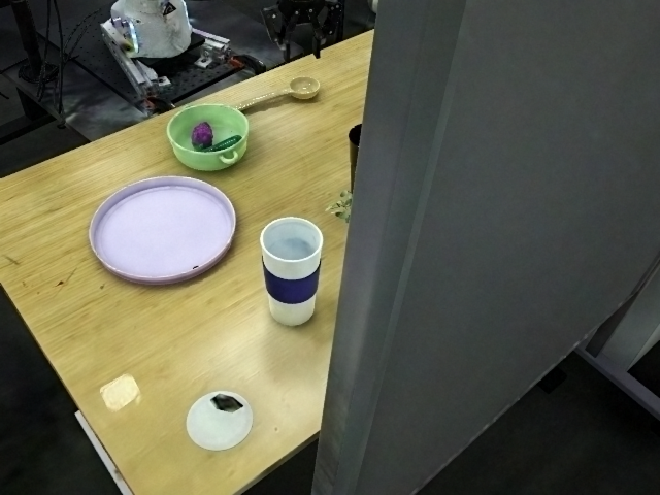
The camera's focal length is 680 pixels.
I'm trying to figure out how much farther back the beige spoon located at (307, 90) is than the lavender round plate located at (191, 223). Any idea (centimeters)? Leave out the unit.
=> 28.9
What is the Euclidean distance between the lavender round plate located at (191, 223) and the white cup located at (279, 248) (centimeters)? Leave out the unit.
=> 24.4
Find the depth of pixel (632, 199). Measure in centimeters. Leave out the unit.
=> 102.9
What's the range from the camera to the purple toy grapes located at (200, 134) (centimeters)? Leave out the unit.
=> 130.4
